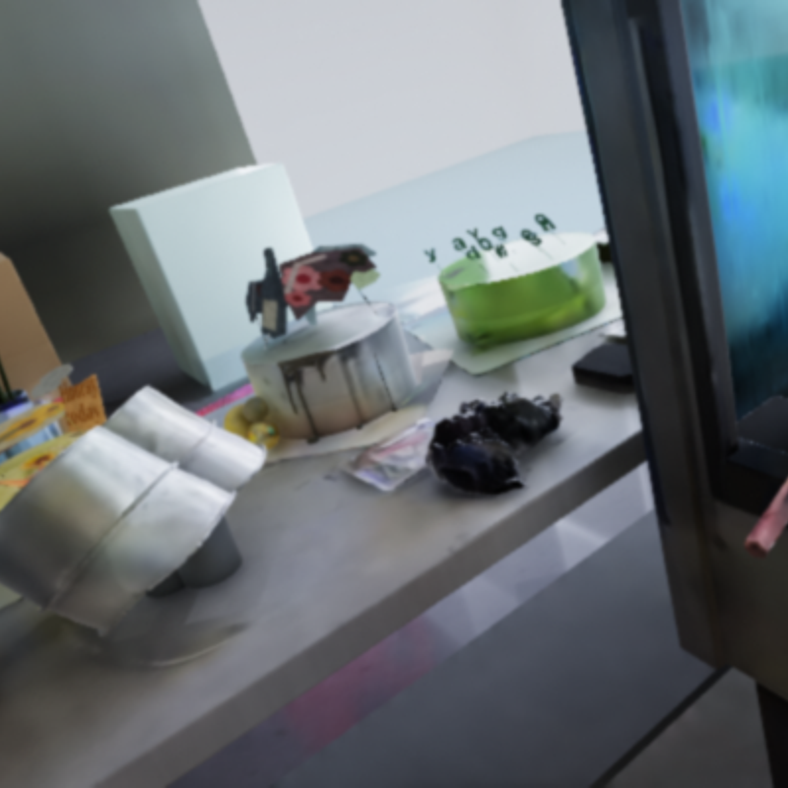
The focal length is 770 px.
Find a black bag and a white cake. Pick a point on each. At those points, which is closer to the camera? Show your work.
Black bag: pixel (503, 428), depth ~ 72.6 cm
White cake: pixel (322, 404), depth ~ 88.4 cm
Depths: 72.6 < 88.4
Closer: black bag
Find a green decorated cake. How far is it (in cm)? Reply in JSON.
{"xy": [513, 324], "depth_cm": 101.3}
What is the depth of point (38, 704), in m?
0.587
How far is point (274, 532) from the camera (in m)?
0.733
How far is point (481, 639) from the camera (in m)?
1.239
